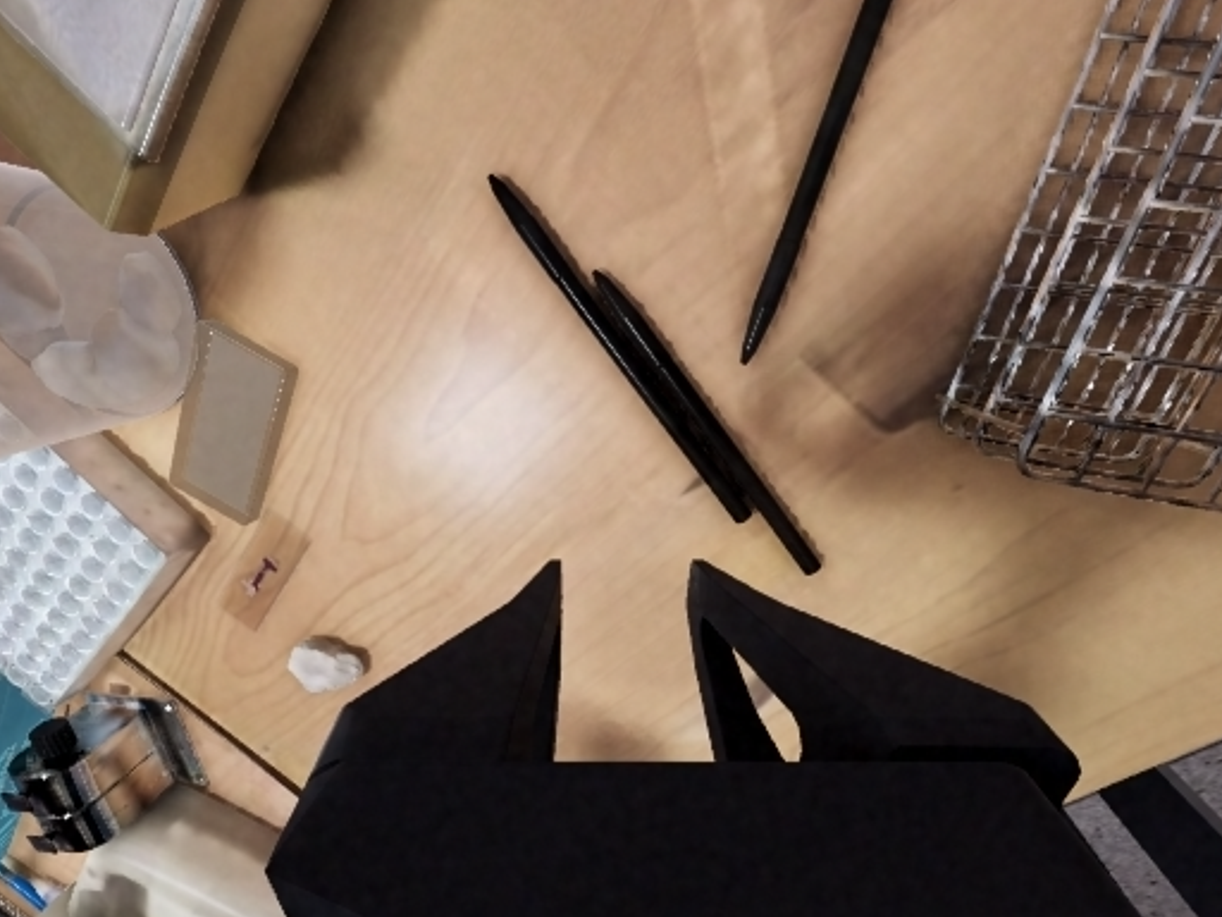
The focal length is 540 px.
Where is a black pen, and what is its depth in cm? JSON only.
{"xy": [619, 306], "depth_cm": 19.1}
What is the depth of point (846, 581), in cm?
21.9
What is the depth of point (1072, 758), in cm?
5.3
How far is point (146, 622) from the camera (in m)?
0.31
